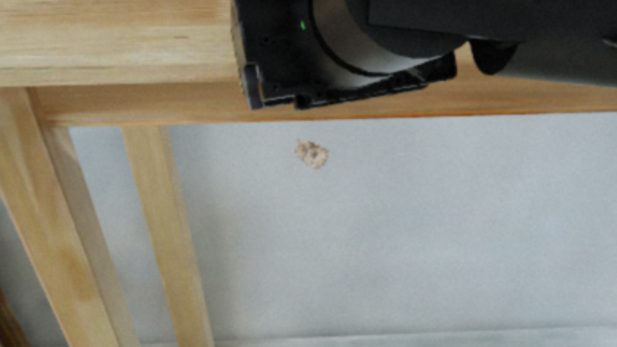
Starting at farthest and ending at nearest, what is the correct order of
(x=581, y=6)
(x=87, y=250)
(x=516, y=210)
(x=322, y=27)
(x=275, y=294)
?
1. (x=275, y=294)
2. (x=516, y=210)
3. (x=87, y=250)
4. (x=322, y=27)
5. (x=581, y=6)

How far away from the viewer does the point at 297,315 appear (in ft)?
4.495

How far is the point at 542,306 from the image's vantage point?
1.368 m

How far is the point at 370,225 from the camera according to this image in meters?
1.206

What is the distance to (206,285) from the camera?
1305 mm

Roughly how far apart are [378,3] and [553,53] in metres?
0.071

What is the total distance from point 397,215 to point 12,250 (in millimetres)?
598

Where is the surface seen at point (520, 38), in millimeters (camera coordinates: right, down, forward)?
(76, -48, 277)

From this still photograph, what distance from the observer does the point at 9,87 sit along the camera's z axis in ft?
1.722

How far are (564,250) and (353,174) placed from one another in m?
0.399

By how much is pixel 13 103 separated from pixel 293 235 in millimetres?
721

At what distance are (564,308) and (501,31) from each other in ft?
3.938

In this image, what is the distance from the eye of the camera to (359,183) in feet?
3.740

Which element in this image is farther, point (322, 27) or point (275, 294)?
point (275, 294)

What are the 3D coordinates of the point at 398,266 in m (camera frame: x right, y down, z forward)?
(0.149, 0.154, 1.280)

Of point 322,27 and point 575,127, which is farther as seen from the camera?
point 575,127

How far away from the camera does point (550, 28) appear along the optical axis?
0.922 feet

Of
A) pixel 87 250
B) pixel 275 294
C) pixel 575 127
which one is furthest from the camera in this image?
pixel 275 294

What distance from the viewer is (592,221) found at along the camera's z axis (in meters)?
1.209

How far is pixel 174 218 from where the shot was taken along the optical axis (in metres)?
1.081

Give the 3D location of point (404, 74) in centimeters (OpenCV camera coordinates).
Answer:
(4.7, -4.8, 38.3)

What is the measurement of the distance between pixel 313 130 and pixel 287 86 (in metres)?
0.695

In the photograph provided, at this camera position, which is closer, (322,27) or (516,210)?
(322,27)
